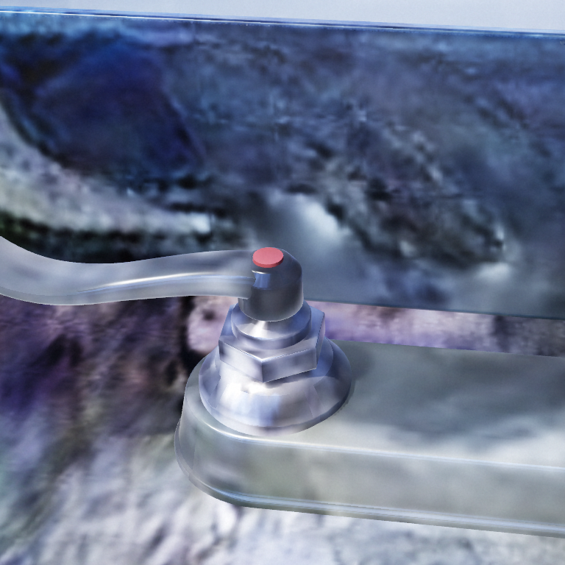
Input: Determine whether the spot at pixel [304, 41] is positioned at a distance of less than 200mm from the camera. True or false?
Output: false
Input: what depth is the faucet handle at [277, 275] at
Use millimeters.
Output: 377mm
Input: distance from camera to the spot at pixel [68, 275] (millimeters)?
Output: 384mm
Input: the camera and the spot at pixel [258, 134] less than 200mm apart? True or false?
Output: false
